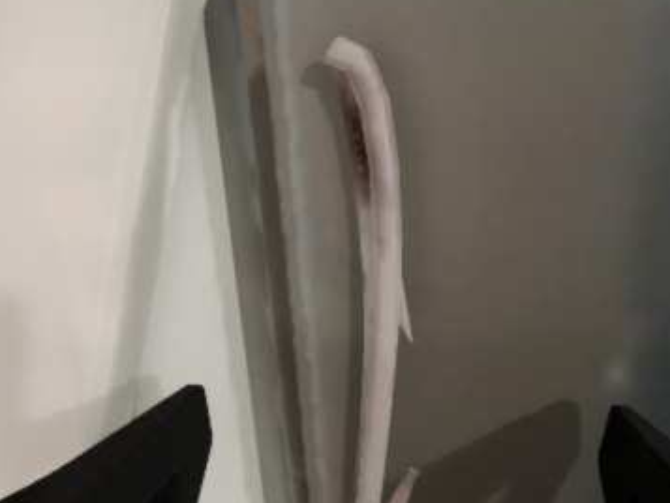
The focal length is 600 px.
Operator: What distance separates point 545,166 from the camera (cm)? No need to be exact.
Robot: 10
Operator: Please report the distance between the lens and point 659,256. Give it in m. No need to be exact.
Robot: 0.10
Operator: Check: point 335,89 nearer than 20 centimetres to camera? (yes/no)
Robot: Yes.
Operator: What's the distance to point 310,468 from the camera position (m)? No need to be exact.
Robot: 0.12
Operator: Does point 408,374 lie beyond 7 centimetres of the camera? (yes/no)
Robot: Yes.
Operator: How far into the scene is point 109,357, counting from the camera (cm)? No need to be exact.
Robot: 13
